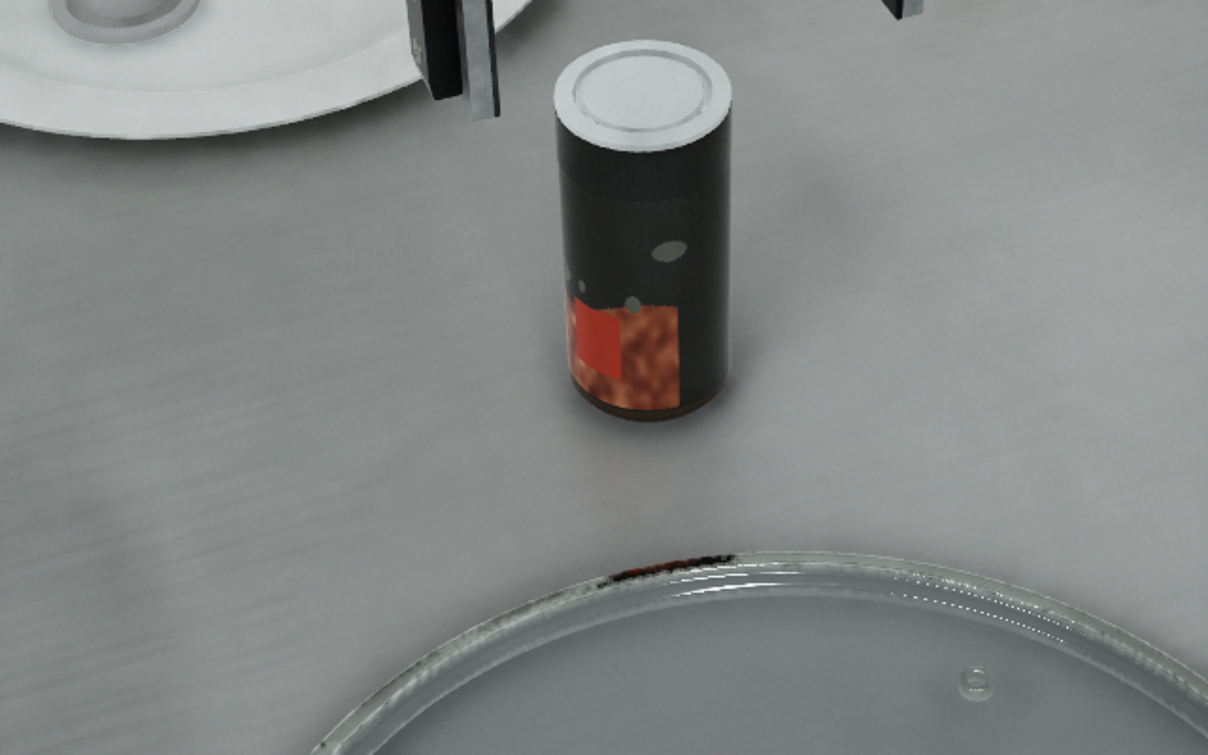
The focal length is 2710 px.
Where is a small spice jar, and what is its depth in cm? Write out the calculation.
Pixel: (625, 340)
Opposite edges: (564, 291), (730, 291)
Apparent size = 730 − 564 = 166 px
Actual size ≈ 4.0 cm
Distance = focal length × actual size / apparent size = 2710 × 4.0 / 166 = 65.3 cm
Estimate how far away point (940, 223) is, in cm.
72.5
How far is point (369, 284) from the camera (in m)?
0.714
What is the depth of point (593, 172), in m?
0.619
